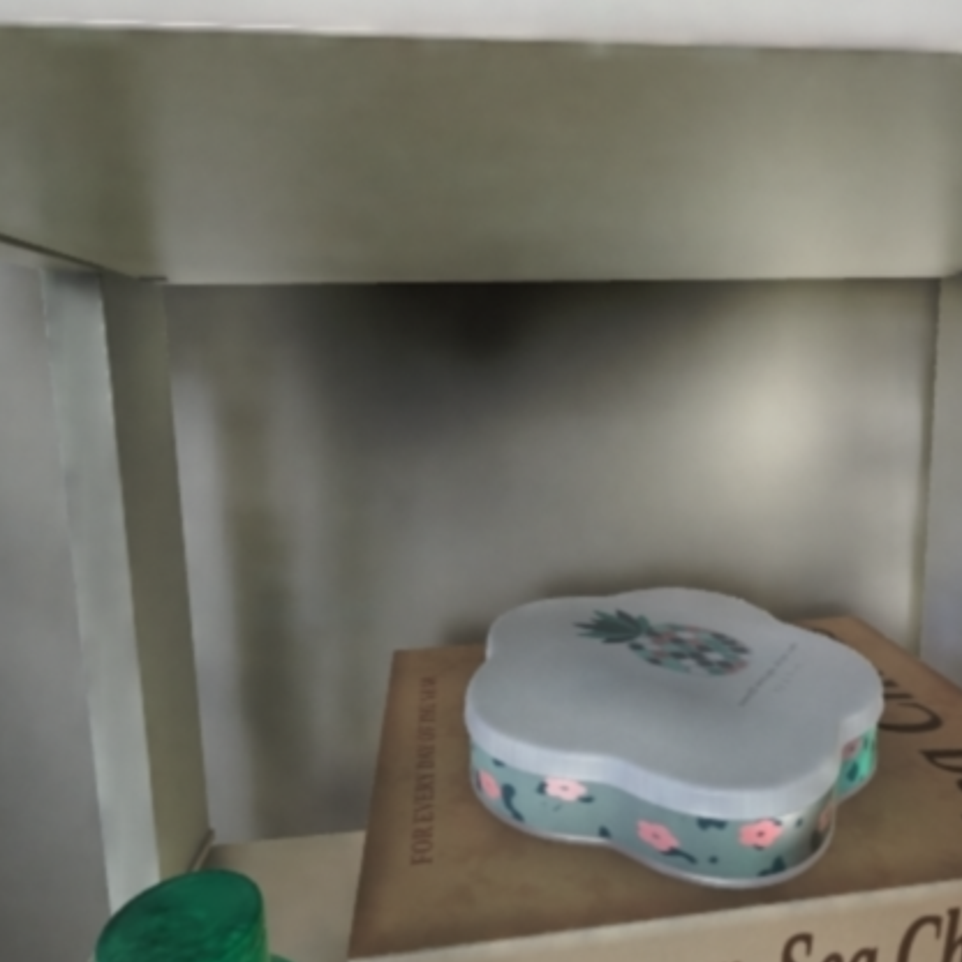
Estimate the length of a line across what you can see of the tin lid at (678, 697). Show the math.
Actual size ≈ 10.0 cm
Opposite edges: (488, 647), (846, 742)
Size in the image = √((846 - 488)² + (742 - 647)²) = 370 px
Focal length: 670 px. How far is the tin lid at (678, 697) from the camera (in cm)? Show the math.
Depth = focal length × actual size / size in the image = 670 × 10.0 / 370 = 18.1 cm
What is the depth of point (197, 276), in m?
0.219
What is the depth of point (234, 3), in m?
0.066
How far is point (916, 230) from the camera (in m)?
0.173
